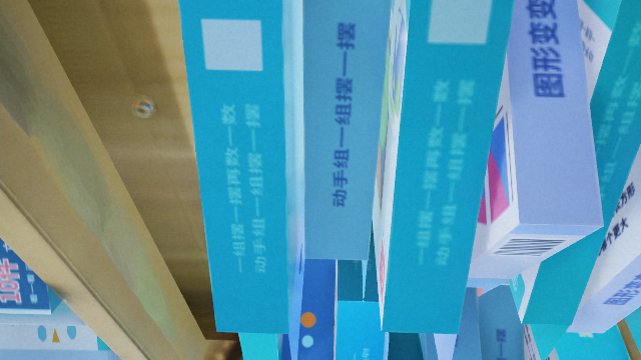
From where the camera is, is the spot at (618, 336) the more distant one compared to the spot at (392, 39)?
yes

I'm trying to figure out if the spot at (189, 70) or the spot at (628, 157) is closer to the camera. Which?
the spot at (189, 70)

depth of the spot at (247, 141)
172 mm

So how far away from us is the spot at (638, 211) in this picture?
193 mm

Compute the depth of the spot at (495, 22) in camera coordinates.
154 mm

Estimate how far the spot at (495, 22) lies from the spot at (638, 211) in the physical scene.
85 mm

